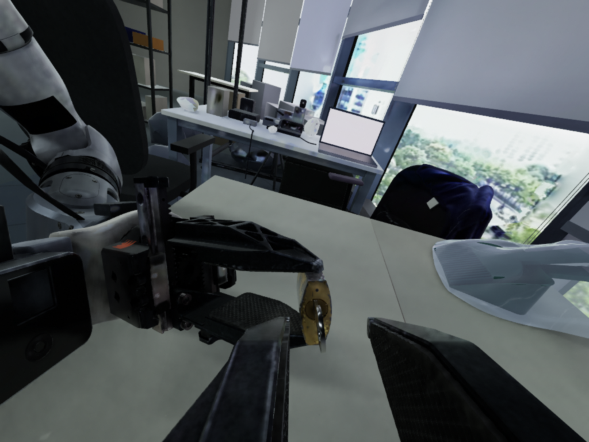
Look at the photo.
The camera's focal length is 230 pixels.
Operator: What's the difference between how far the clear plastic bag at (561,260) is and how far the brass padlock at (310,292) is from the camera? Round it. Use a full sentence.
Robot: The range offset of the clear plastic bag at (561,260) beyond the brass padlock at (310,292) is 0.29 m.
Operator: Report the depth value at the spot at pixel (328,205). Round it. Use a full sentence.
Robot: Looking through the camera, the spot at pixel (328,205) is about 1.48 m away.
Operator: Now find how far the spot at pixel (238,219) is from the brass padlock at (310,292). Round it. Use a full sentence.
Robot: The actual distance between the brass padlock at (310,292) and the spot at pixel (238,219) is close to 0.37 m.
Operator: is the spot at pixel (403,203) more distant from the lens than the spot at pixel (238,219)
(Y/N)
Robot: Y
